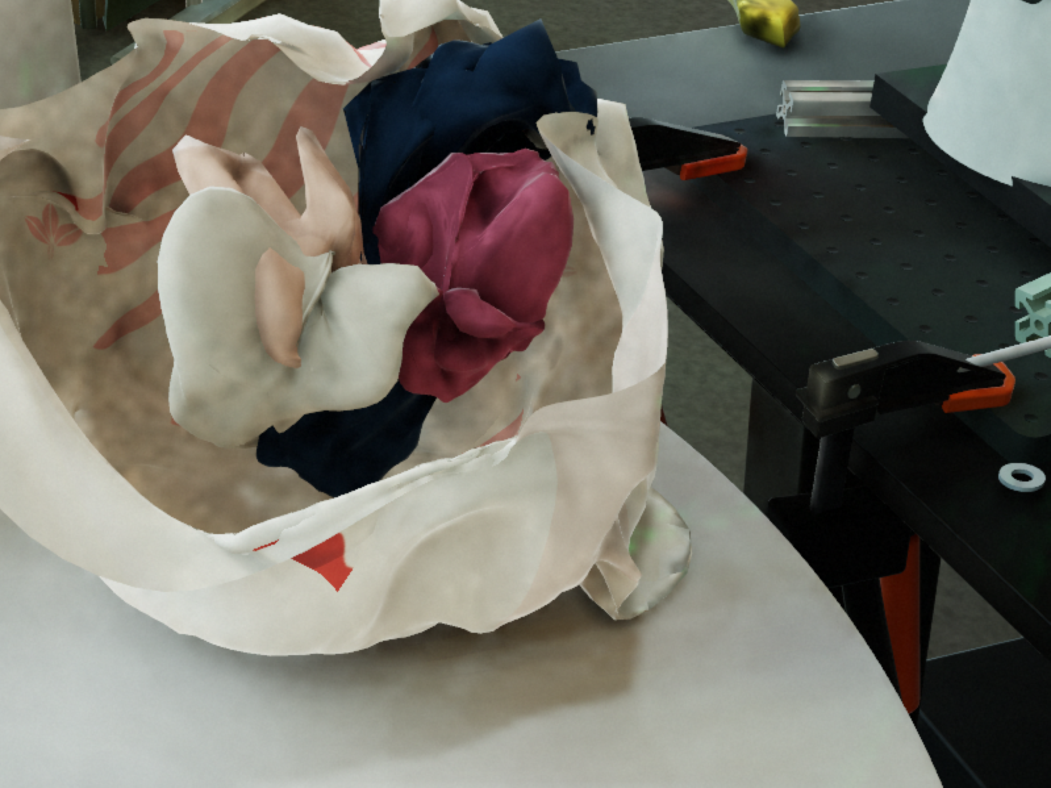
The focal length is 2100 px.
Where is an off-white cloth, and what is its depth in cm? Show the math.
Pixel: (199, 308)
Edge pixels: (224, 448), (304, 255)
Size in pixels = sqrt((304 - 224)**2 + (448 - 255)**2) = 209 px
Physical size ~ 7.9 cm
Depth = focal length * physical size / size in pixels = 2100 * 7.9 / 209 = 79.4 cm
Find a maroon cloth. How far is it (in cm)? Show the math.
Pixel: (454, 226)
Edge pixels: (460, 152), (497, 362)
Size in pixels = sqrt((497 - 460)**2 + (362 - 152)**2) = 213 px
Physical size ~ 8.4 cm
Depth = focal length * physical size / size in pixels = 2100 * 8.4 / 213 = 82.8 cm
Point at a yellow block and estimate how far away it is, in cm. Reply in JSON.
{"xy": [757, 19], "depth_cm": 124.1}
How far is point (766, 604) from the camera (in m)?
0.85
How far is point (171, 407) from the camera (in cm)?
77.5
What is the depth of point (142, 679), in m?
0.80
